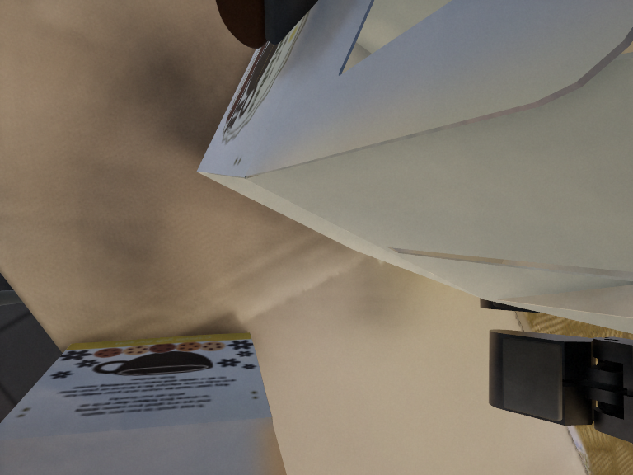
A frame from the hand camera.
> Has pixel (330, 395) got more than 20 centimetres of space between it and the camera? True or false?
True
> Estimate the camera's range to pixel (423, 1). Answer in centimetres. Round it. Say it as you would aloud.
Seventeen centimetres
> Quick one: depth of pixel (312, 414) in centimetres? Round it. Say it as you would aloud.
Twenty-nine centimetres
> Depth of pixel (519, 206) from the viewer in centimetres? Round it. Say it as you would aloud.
Six centimetres
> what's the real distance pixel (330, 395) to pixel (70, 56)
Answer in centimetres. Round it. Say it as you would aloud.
Twenty-six centimetres
